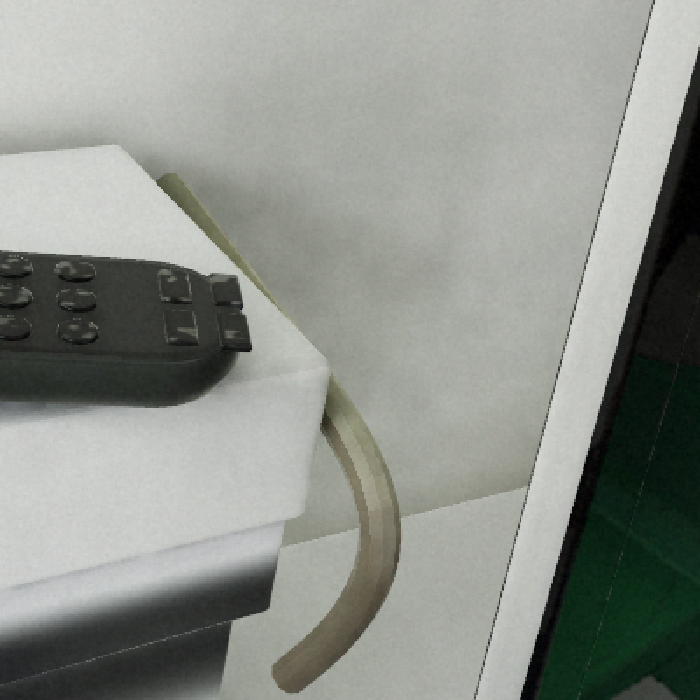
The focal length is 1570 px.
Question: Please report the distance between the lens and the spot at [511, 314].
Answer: 52.8 centimeters.

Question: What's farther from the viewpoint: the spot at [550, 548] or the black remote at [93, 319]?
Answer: The black remote at [93, 319].

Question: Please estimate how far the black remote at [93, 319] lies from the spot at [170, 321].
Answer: 1.4 centimeters.

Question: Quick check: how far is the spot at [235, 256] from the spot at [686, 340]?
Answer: 16.9 centimeters.

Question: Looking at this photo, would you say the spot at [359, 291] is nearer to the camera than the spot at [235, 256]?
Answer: No.

